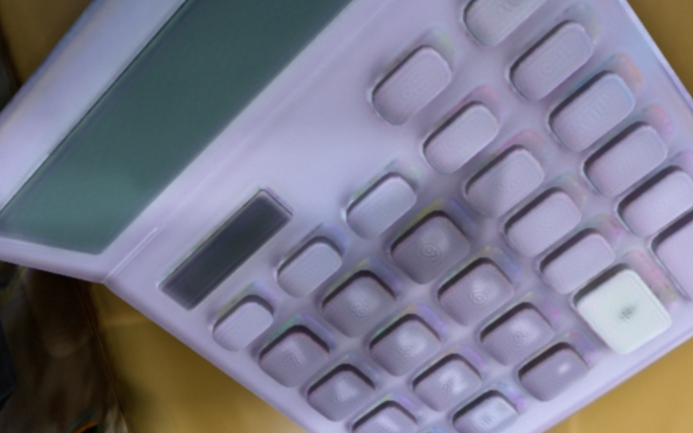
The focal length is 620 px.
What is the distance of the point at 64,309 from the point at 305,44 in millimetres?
92

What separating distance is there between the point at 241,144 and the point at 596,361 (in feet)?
0.336

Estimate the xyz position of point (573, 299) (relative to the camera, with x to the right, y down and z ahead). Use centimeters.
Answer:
(5.2, 1.9, 14.3)

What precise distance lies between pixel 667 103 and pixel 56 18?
124mm

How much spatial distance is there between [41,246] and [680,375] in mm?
167

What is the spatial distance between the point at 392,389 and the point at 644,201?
0.074 meters

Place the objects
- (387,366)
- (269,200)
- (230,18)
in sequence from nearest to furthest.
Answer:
(230,18) < (269,200) < (387,366)

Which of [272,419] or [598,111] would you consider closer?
[598,111]

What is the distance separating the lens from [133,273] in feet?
0.440

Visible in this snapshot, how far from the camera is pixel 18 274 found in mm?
135

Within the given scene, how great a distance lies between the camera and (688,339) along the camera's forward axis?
0.500 feet

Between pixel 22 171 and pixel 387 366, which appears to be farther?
pixel 387 366

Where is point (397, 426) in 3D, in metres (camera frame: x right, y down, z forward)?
(0.013, 0.054, 0.159)

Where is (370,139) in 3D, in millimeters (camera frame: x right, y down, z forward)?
(5, -15, 120)

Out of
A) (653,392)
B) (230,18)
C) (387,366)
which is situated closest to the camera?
(230,18)

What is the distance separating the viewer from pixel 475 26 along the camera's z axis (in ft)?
0.352

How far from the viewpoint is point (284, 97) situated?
114mm

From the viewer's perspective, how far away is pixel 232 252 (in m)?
0.131

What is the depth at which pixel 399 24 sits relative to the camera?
0.357 feet

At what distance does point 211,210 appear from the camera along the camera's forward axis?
0.127 m

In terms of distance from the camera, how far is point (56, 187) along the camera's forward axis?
11.0 centimetres

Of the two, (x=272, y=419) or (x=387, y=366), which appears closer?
(x=387, y=366)

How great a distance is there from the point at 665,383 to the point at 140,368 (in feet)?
0.485
